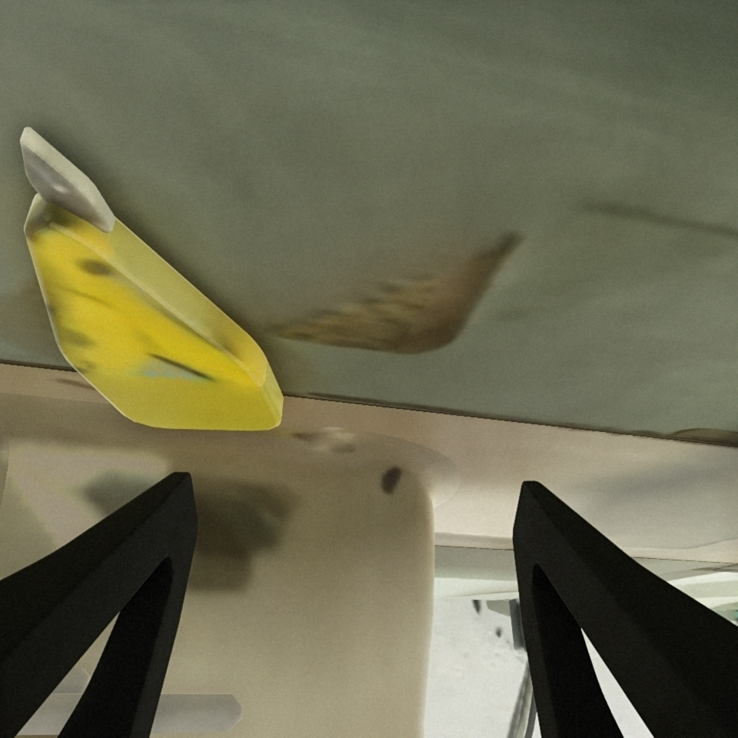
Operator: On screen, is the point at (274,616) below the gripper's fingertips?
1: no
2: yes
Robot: 2
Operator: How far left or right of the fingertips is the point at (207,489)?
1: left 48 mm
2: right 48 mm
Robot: 1
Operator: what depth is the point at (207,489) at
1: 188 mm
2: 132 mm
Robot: 1
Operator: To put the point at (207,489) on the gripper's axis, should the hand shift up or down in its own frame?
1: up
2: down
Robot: 2
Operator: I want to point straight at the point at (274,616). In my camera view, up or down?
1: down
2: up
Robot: 1
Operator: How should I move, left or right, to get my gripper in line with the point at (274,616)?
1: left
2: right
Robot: 1
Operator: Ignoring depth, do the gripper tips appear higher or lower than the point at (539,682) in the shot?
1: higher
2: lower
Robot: 1
